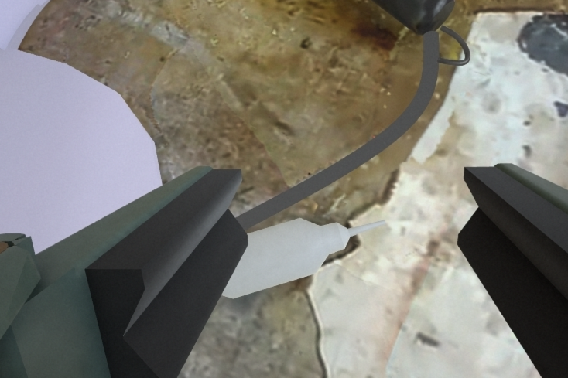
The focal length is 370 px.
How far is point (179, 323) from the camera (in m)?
0.06
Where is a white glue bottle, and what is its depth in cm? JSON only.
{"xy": [295, 240], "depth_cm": 16.4}
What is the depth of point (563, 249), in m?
0.05
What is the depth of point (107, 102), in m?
0.21
